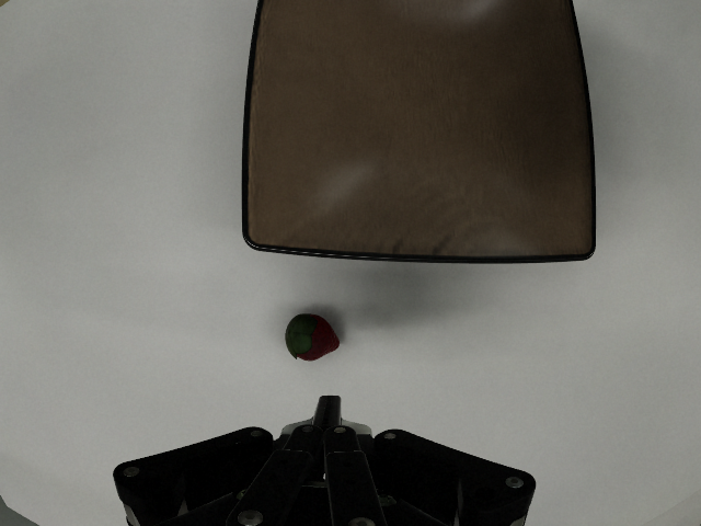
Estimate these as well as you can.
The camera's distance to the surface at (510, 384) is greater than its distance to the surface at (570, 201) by 7 centimeters.
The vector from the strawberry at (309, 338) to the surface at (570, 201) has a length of 18 centimeters.
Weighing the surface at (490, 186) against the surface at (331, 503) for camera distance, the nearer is the surface at (331, 503).
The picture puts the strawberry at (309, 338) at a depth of 21 centimeters.
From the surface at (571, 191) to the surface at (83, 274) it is 38 centimeters.
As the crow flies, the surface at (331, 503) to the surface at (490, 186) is 19 centimeters.
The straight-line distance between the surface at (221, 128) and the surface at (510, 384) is 30 centimeters.
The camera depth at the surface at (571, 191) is 18 centimeters.
